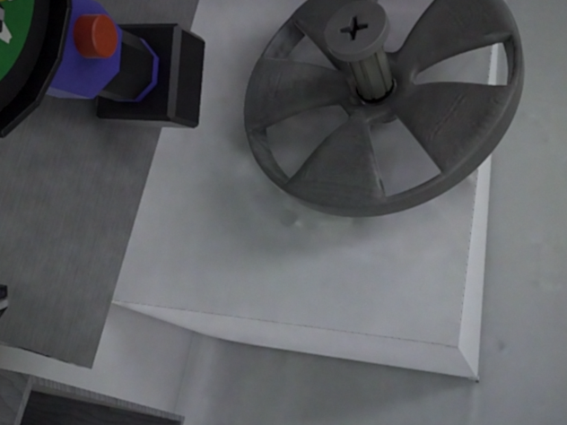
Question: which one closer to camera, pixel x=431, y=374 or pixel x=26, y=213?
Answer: Pixel x=26, y=213.

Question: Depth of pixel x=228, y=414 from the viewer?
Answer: About 105.1 centimetres.

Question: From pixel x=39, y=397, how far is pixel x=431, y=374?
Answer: About 63.8 centimetres.

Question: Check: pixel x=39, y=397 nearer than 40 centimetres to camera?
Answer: Nope.

